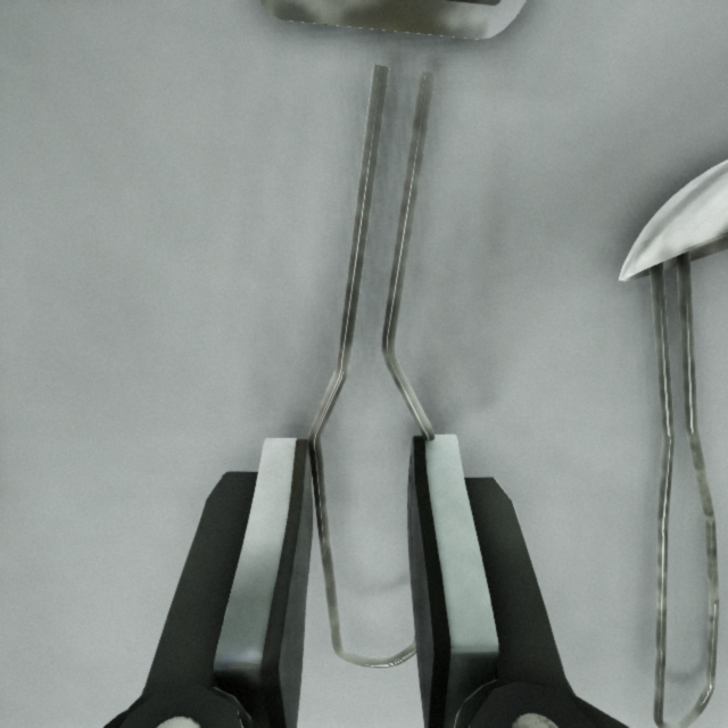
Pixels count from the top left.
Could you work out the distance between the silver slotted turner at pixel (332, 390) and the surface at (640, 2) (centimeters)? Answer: 6.3 centimeters or so.
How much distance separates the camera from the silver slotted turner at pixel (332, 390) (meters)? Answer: Maybe 0.081 meters.
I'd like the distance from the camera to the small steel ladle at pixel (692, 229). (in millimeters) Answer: Around 62 millimeters.
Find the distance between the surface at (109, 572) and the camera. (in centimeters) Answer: It's roughly 11.9 centimeters from the lens.
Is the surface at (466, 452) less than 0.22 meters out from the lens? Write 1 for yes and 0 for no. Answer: 1
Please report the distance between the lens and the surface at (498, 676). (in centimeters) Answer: Maybe 6.0 centimeters.
